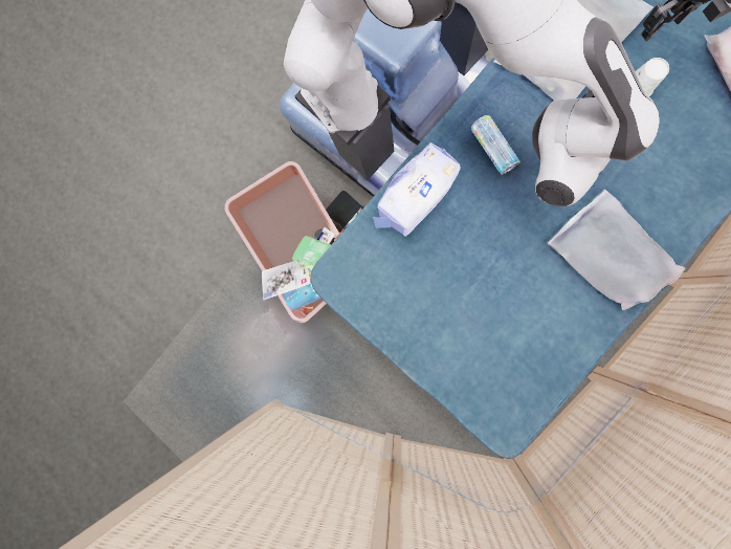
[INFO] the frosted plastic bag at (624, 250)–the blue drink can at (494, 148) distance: 39.6 centimetres
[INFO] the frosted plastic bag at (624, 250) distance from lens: 99.3 centimetres
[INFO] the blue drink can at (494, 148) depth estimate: 103.5 centimetres
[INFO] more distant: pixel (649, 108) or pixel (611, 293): pixel (611, 293)
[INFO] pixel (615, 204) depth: 102.5 centimetres
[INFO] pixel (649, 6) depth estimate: 104.4 centimetres
